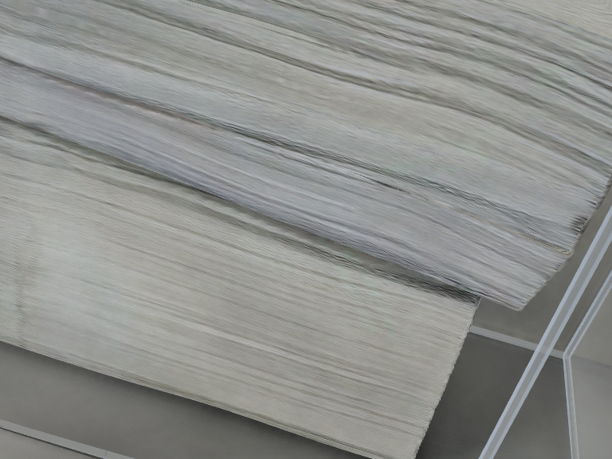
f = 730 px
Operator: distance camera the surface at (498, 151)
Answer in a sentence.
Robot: In camera coordinates, the surface at (498, 151) has a depth of 0.154 m.
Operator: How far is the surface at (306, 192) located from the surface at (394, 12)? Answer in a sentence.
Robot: The 3D distance between the surface at (306, 192) and the surface at (394, 12) comes to 0.051 m.
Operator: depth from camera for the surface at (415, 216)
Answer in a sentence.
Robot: Measured from the camera, the surface at (415, 216) is 0.171 m away.
